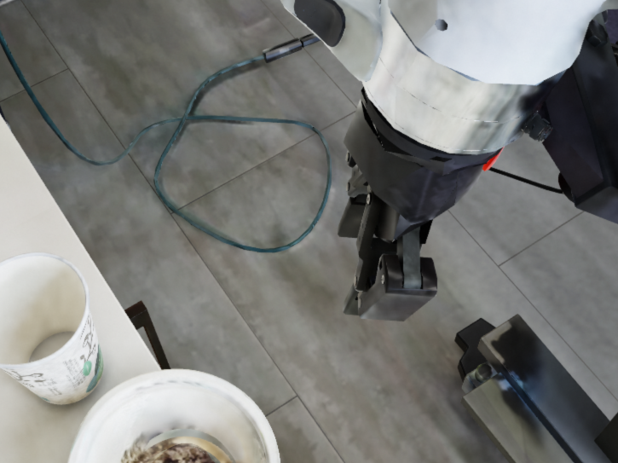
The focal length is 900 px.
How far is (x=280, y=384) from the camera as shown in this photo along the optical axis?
1.625m

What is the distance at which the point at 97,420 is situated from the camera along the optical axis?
0.647 meters

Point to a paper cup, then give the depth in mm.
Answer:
(20, 313), 686 mm

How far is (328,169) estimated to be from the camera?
6.078 ft

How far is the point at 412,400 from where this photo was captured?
5.266 feet

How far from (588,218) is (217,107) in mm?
804

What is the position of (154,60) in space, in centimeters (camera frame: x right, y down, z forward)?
(-34.5, -38.1, 201.9)

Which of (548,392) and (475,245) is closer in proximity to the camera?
(548,392)

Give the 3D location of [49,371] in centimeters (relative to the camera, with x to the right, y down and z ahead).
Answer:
(-18.1, 9.7, 62.9)

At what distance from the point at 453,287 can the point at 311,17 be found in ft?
4.410

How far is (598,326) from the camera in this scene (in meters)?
1.670

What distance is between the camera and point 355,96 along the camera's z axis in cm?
195.6

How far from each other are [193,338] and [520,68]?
1374 mm

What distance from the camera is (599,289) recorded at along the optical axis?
170.9 centimetres

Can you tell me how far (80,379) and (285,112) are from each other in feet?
4.336

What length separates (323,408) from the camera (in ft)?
5.253

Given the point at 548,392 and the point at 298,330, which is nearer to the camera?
the point at 548,392

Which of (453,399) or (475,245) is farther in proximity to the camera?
(475,245)
